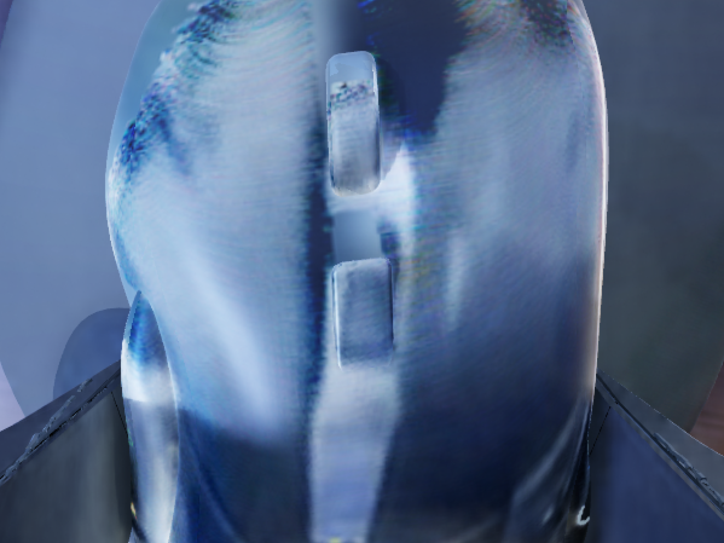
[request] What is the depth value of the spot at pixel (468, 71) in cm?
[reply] about 12.0 centimetres
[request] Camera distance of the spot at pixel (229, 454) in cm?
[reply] about 11.9 centimetres
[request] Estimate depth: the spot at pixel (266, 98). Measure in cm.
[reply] about 12.1 centimetres
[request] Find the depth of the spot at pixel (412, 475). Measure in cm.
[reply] about 11.6 centimetres
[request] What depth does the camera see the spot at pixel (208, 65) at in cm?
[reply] about 12.3 centimetres
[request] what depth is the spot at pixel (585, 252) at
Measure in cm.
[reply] about 12.1 centimetres
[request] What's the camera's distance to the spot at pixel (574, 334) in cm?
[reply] about 12.0 centimetres
